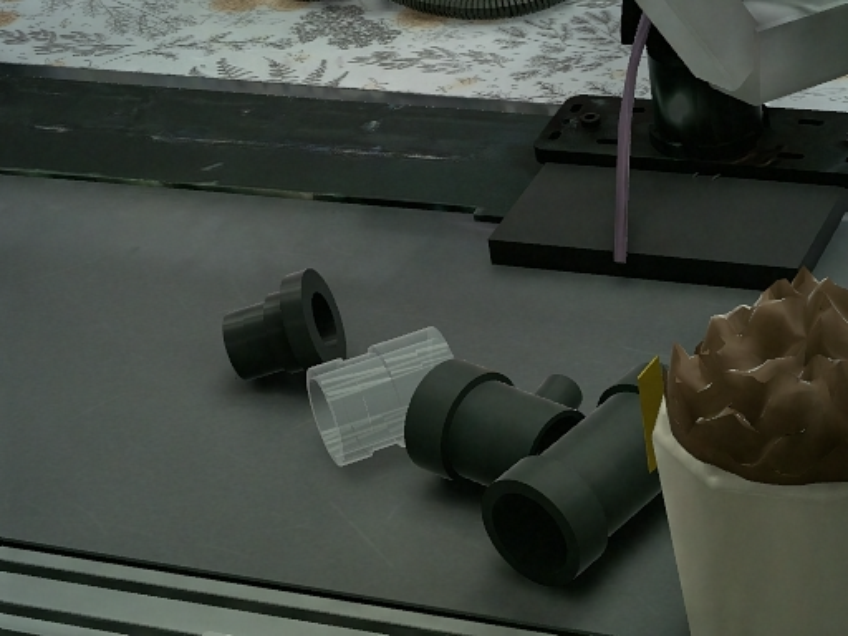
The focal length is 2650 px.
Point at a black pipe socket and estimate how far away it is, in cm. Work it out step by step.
Position in the image: (303, 318)
Opposite edges: (224, 344), (339, 310)
Apparent size = √((339 − 224)² + (344 − 310)²) = 120 px
True size ≈ 6.8 cm
Depth = focal length × true size / apparent size = 2650 × 6.8 / 120 = 150.2 cm
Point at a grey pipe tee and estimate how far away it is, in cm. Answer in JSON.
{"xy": [549, 499], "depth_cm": 120.0}
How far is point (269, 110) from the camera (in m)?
1.699
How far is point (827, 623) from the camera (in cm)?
110.5
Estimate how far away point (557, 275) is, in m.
1.476
